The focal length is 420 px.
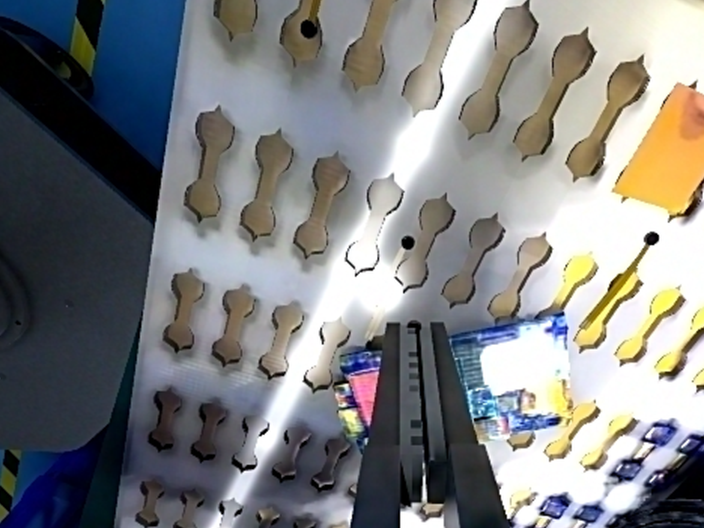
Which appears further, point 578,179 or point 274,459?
point 274,459

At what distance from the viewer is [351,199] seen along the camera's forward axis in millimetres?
115

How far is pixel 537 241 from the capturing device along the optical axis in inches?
4.58

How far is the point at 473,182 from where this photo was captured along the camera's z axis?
0.110m

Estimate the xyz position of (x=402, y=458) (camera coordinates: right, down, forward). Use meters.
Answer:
(0.009, 0.032, 0.067)

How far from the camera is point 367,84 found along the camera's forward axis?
10.7cm

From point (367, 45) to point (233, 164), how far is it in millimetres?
44

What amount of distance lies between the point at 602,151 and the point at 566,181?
0.037ft

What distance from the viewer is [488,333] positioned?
122 millimetres

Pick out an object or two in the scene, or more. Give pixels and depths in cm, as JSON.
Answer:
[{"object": "yellow strip", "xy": [655, 238], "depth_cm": 10.8}]

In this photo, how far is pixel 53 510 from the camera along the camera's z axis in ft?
3.204

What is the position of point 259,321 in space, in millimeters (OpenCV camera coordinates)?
(-28, 18, 133)

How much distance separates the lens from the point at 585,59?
99mm

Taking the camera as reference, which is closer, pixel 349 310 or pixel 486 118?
pixel 486 118

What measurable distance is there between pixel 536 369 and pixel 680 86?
8.3 cm

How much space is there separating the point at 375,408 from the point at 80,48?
1035mm

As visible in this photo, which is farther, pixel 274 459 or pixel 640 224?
pixel 274 459

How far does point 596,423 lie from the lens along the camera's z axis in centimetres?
13.5
